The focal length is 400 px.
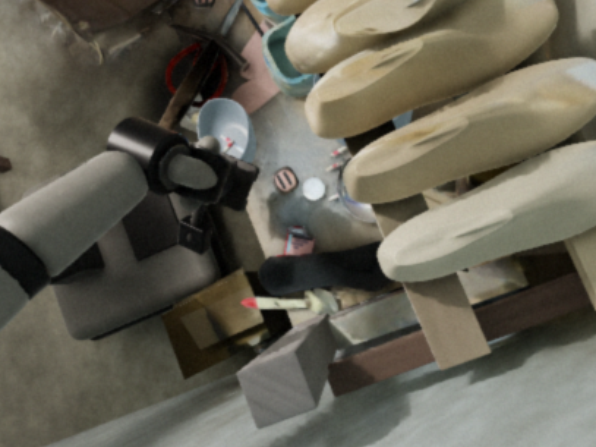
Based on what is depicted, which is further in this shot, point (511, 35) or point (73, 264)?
point (73, 264)

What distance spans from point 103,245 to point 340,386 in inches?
35.56

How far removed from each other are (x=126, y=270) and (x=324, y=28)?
0.914m

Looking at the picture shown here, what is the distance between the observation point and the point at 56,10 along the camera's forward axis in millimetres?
1157

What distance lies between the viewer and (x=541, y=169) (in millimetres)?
365

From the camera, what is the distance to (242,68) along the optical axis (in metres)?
0.714

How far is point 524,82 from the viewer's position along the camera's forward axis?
1.229ft

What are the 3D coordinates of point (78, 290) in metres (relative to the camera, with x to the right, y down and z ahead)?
(-0.609, 0.193, 1.114)

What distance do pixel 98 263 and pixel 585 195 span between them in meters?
1.082

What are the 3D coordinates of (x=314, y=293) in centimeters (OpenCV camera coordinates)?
(2.7, 12.0, 65.5)

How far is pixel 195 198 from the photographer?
438mm

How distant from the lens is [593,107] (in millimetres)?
369

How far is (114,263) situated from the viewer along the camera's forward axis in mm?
1104

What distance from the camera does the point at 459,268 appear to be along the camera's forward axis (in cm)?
36.5

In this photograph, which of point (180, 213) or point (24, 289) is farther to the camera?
point (180, 213)

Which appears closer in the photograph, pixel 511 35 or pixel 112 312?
pixel 511 35

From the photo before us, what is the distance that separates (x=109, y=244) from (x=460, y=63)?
101.3cm
